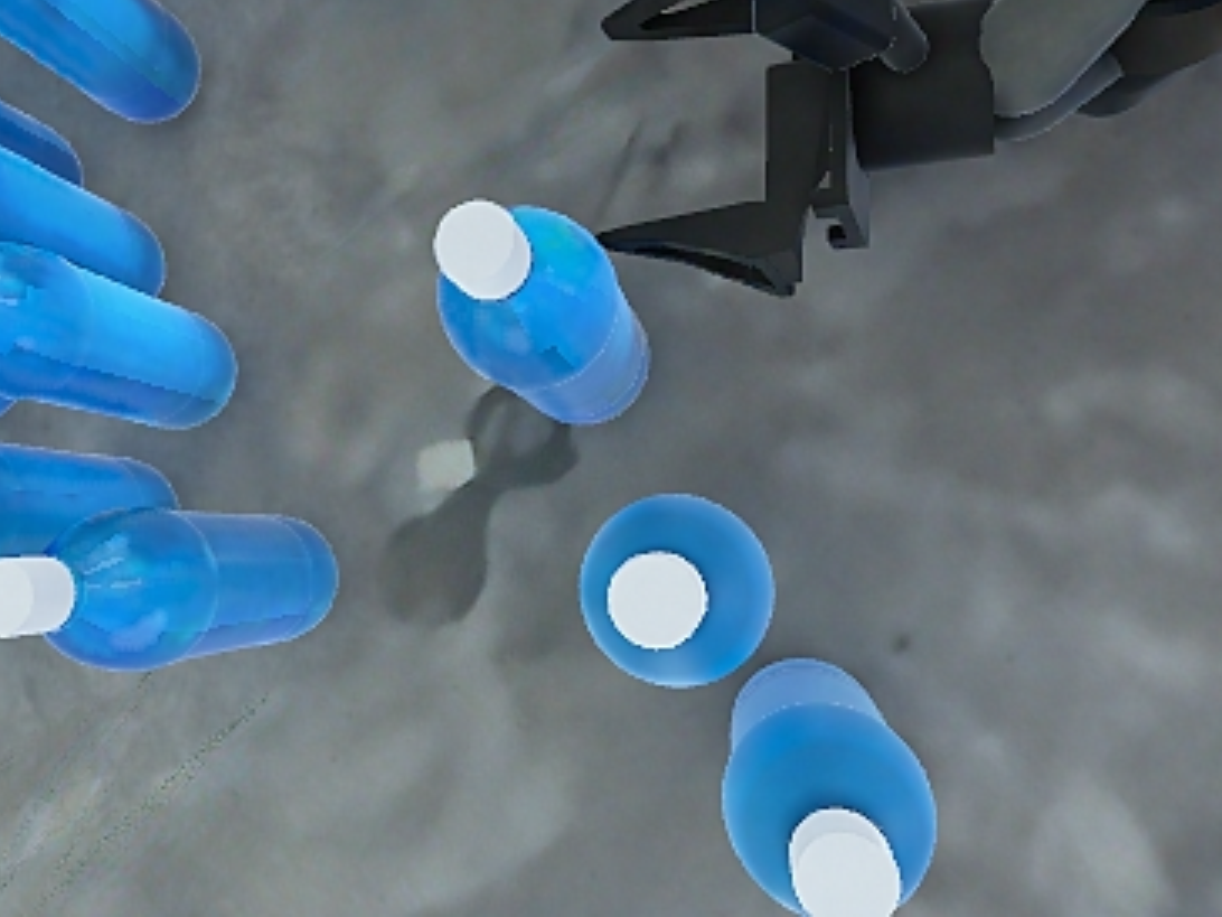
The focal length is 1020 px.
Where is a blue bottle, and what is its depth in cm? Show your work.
Pixel: (595, 334)
Opposite edges: (491, 379), (611, 265)
Size in the image = √((611 − 491)² + (379 − 265)²) = 166 px
Real size ≈ 6.8 cm
Distance from the camera = focal length × real size / size in the image = 1020 × 6.8 / 166 = 41.8 cm
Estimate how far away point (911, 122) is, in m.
0.355
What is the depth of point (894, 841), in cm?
33.7
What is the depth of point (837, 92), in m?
0.354
